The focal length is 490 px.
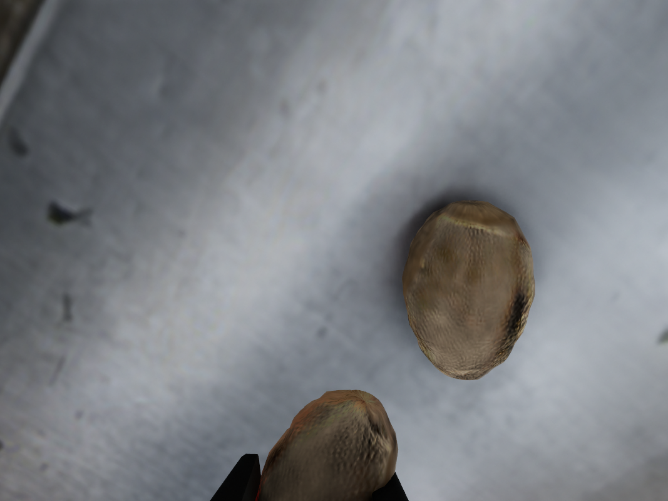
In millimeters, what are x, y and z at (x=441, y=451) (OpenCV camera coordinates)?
(42, 79, 193)

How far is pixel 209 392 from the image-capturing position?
19.5 centimetres

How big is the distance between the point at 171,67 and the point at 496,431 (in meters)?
0.172

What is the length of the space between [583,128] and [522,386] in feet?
0.304

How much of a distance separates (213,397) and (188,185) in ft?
0.281

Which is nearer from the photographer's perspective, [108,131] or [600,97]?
[600,97]

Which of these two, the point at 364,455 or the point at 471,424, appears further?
the point at 471,424

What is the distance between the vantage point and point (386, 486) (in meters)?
0.086

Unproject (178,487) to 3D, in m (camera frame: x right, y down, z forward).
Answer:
(-0.068, 0.103, 0.216)

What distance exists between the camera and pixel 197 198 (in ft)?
0.541

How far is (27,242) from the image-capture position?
178 mm

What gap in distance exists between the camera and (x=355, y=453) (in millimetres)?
84

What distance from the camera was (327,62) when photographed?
0.474ft

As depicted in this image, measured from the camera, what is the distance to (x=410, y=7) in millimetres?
137

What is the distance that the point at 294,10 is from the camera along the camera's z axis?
0.140 meters

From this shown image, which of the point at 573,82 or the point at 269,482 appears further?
the point at 573,82

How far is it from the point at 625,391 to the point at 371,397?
0.129m
